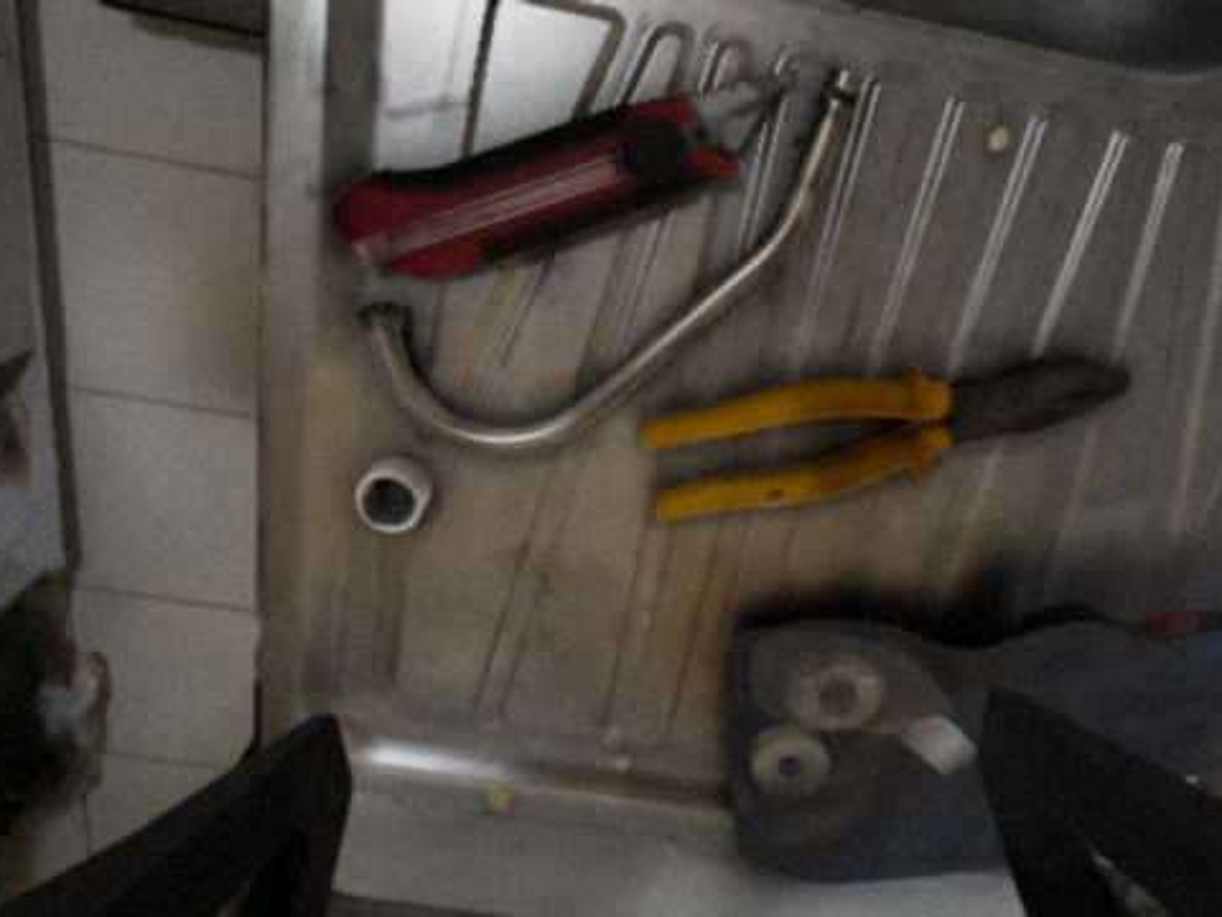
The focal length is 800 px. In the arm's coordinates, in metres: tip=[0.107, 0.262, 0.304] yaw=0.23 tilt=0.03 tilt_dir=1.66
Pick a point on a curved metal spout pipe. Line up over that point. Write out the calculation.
Curved metal spout pipe: at (831, 105)
Spot straight below the gripper: (637, 326)
Gap right in the picture ≈ 0.076 m
Gap up in the picture ≈ 0.085 m
Picture right, in the arm's axes = (cos(yaw), sin(yaw)) = (cos(0.23), sin(0.23)) = (0.974, 0.228)
Picture up, in the arm's axes = (-sin(yaw), cos(yaw)) = (-0.228, 0.974)
Move = gap right · picture right + gap up · picture up = 0.076 · (0.974, 0.228) + 0.085 · (-0.228, 0.974) = (0.055, 0.100) m
Goal = tip + move = (0.107, 0.262) + (0.055, 0.100) = (0.162, 0.362) m
Length of the move = √(0.055² + 0.100²) = 0.114 m
Already lined up (within 0.02 m)? 0.114 ≥ 0.02, so no
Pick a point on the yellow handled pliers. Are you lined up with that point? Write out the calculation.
Yellow handled pliers: at (1034, 393)
Spot straight below the gripper: (637, 326)
Gap right in the picture ≈ 0.173 m
Gap up in the picture ≈ -0.034 m
Picture right, in the arm's axes = (cos(yaw), sin(yaw)) = (cos(0.23), sin(0.23)) = (0.974, 0.228)
Picture up, in the arm's axes = (-sin(yaw), cos(yaw)) = (-0.228, 0.974)
Move = gap right · picture right + gap up · picture up = 0.173 · (0.974, 0.228) + (-0.034) · (-0.228, 0.974) = (0.176, 0.006) m
Goal = tip + move = (0.107, 0.262) + (0.176, 0.006) = (0.283, 0.268) m
Length of the move = √(0.176² + 0.006²) = 0.176 m
Lined up (within 0.02 m)? 0.176 ≥ 0.02, so no
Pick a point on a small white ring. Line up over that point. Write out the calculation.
Small white ring: at (398, 515)
Spot straight below the gripper: (637, 326)
Gap right in the picture ≈ -0.115 m
Gap up in the picture ≈ -0.081 m
Picture right, in the arm's axes = (cos(yaw), sin(yaw)) = (cos(0.23), sin(0.23)) = (0.974, 0.228)
Picture up, in the arm's axes = (-sin(yaw), cos(yaw)) = (-0.228, 0.974)
Move = gap right · picture right + gap up · picture up = -0.115 · (0.974, 0.228) + (-0.081) · (-0.228, 0.974) = (-0.094, -0.105) m
Goal = tip + move = (0.107, 0.262) + (-0.094, -0.105) = (0.013, 0.157) m
Length of the move = √((-0.094)² + (-0.105)²) = 0.141 m
Already lined up (within 0.02 m)? 0.141 ≥ 0.02, so no
